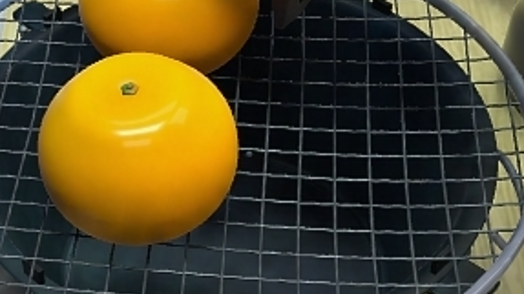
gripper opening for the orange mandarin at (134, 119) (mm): 73
